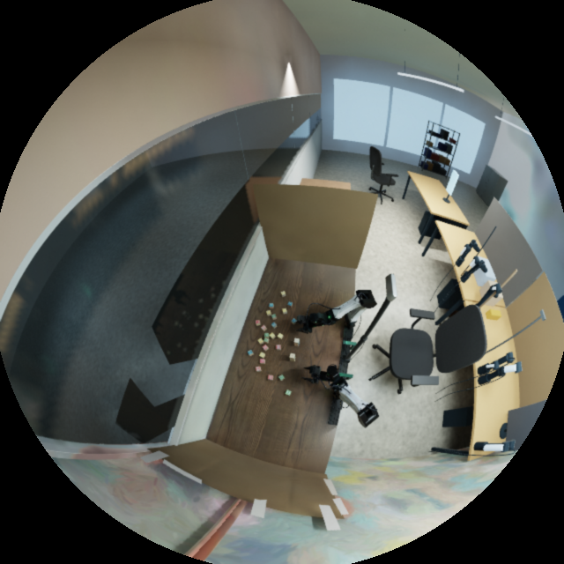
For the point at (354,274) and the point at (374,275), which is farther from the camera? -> It's the point at (374,275).
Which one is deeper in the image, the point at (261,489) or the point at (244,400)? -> The point at (244,400) is farther.
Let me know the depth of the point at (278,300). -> It's about 1.59 metres away.
